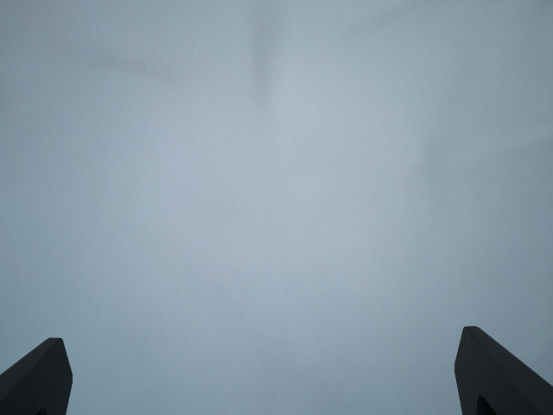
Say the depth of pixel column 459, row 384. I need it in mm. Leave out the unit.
130

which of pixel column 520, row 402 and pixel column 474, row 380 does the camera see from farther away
pixel column 474, row 380

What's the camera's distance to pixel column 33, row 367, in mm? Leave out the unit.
114

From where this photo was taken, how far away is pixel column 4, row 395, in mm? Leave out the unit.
103

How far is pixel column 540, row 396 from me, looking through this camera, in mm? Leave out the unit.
97

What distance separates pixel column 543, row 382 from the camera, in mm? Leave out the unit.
102

